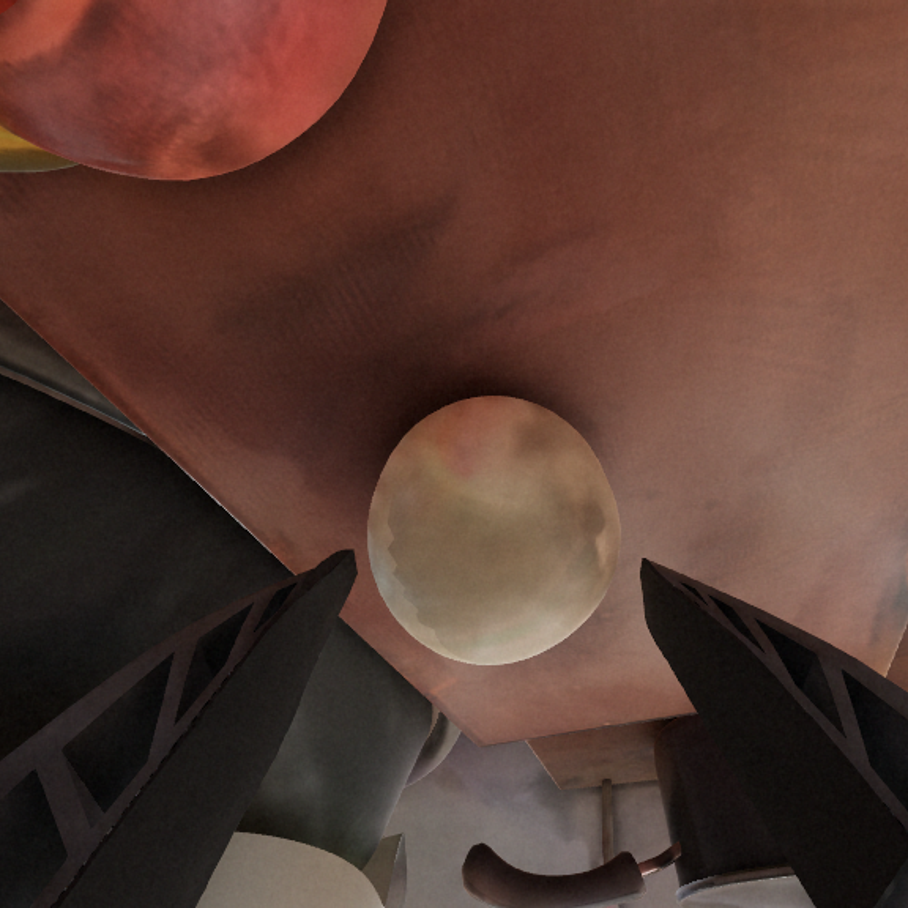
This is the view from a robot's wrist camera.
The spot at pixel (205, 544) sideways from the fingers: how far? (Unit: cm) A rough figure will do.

12 centimeters to the left

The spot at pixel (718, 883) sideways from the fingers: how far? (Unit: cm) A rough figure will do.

14 centimeters to the right

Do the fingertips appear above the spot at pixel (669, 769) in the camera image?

Yes

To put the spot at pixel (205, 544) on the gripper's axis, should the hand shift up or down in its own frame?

Down

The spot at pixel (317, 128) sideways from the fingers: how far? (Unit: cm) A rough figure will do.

4 centimeters to the left

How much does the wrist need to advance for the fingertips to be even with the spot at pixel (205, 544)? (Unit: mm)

About 52 millimeters

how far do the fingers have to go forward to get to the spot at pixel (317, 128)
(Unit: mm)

About 22 millimeters

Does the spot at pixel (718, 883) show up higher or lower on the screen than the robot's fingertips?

Lower

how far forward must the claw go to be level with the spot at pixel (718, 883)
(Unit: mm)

About 28 millimeters

